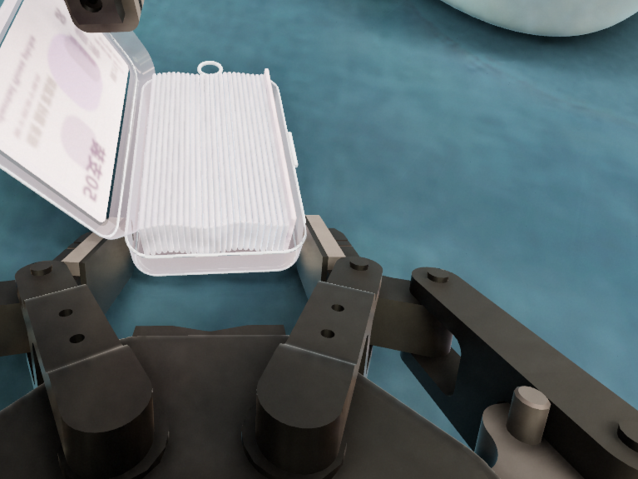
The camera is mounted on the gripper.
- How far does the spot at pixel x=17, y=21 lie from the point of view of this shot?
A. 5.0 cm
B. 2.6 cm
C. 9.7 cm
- C.
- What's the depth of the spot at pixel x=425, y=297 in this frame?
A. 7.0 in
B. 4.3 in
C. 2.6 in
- B.
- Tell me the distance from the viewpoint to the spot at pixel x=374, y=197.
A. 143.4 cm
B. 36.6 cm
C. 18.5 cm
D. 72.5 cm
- C.
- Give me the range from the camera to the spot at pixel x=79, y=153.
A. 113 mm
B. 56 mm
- A.
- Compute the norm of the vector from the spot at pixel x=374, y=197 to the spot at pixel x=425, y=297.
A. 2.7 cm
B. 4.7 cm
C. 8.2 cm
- C.
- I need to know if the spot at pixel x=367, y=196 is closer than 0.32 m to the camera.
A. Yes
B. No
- A.
